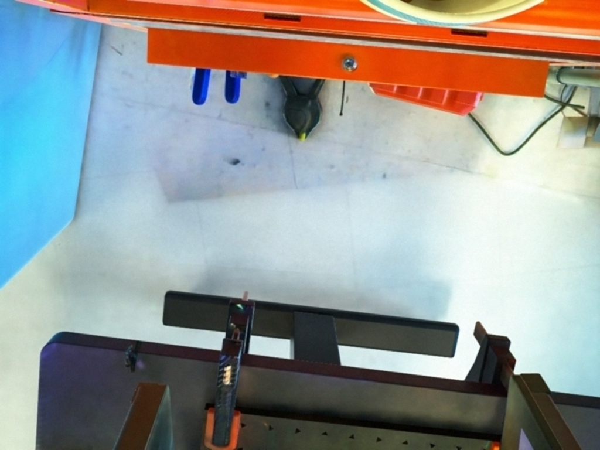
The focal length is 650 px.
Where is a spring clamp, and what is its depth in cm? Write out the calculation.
Position in the image: (302, 124)
Edge pixels: (283, 107), (321, 110)
Apparent size = sqrt((321 - 283)^2 + (110 - 107)^2) = 38 px
Physical size ≈ 7.3 cm
Distance = focal length * physical size / apparent size = 650 * 7.3 / 38 = 124.9 cm
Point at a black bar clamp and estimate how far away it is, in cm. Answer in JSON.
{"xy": [235, 333], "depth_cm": 61.8}
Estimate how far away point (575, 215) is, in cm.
134.2
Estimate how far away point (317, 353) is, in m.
1.105
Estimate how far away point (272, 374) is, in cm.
60.5
